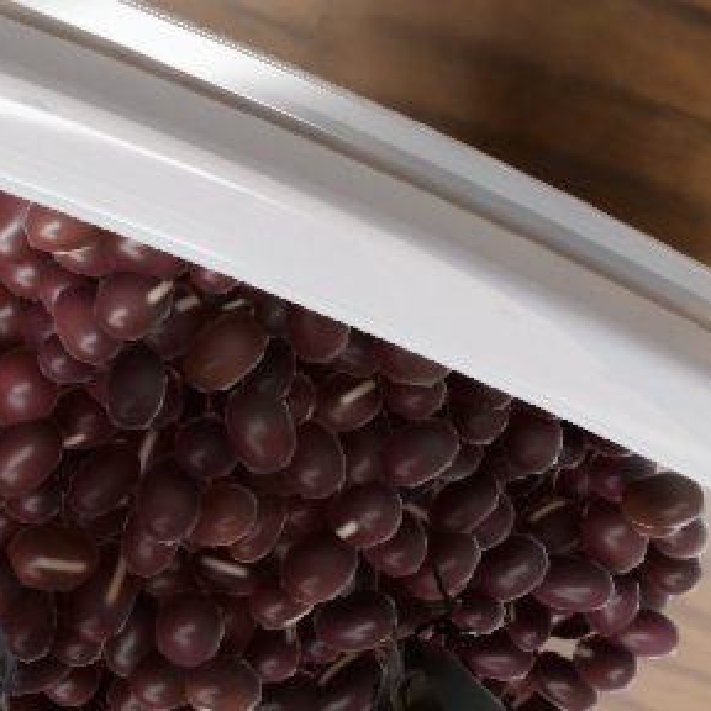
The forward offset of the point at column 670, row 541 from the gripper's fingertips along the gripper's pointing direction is 2 cm.
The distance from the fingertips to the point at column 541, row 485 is 5 cm.
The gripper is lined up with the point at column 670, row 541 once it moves 5 cm to the right and 0 cm up.
